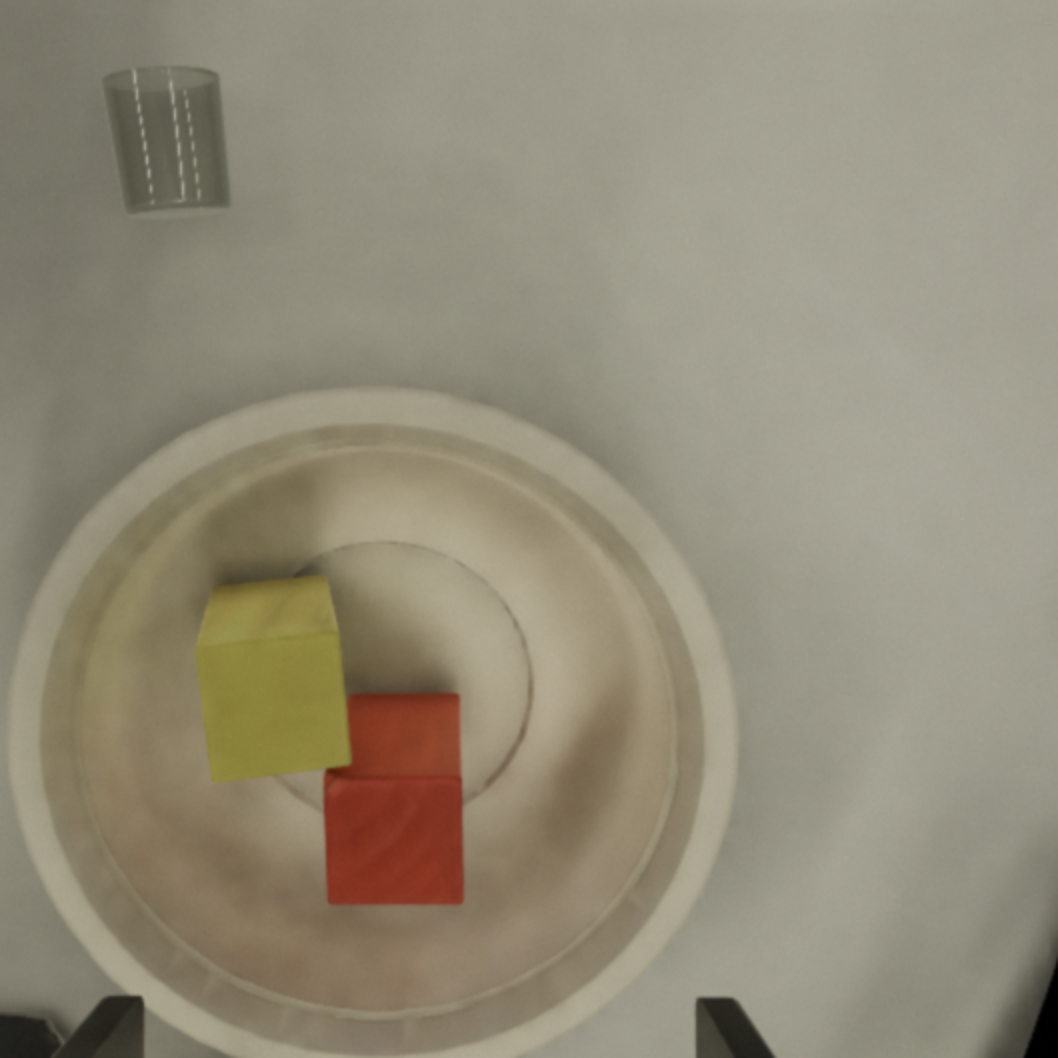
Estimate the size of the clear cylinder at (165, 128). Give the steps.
Actual span: about 3.2 cm
Edge pixels: (158, 66), (175, 217)
Apparent span = sqrt((175 - 158)^2 + (217 - 66)^2) = 152 px
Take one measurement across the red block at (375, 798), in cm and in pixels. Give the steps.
Actual span: about 2.8 cm
Edge pixels: (324, 798), (461, 798)
Apparent span = 461 - 324 = 137 px
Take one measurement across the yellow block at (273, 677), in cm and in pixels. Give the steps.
Actual span: about 2.8 cm
Edge pixels: (200, 686), (341, 669)
Apparent span = sqrt((341 - 200)^2 + (686 - 669)^2) = 142 px
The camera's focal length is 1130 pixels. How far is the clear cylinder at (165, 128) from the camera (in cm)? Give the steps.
Distance = focal length * actual span / apparent span = 1130 * 3.2 / 152 = 23.8 cm
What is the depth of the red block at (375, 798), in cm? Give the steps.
Distance = focal length * actual span / apparent span = 1130 * 2.8 / 137 = 23.1 cm
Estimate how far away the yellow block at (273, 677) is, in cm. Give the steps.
Distance = focal length * actual span / apparent span = 1130 * 2.8 / 142 = 22.3 cm
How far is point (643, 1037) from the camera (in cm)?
31.9
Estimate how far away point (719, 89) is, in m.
0.270
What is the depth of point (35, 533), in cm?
28.9
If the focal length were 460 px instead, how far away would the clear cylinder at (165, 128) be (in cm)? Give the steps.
Distance = focal length * actual span / apparent span = 460 * 3.2 / 152 = 9.7 cm
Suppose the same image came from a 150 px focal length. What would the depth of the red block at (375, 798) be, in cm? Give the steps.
Distance = focal length * actual span / apparent span = 150 * 2.8 / 137 = 3.1 cm
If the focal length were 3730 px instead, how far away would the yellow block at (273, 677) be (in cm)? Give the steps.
Distance = focal length * actual span / apparent span = 3730 * 2.8 / 142 = 73.5 cm
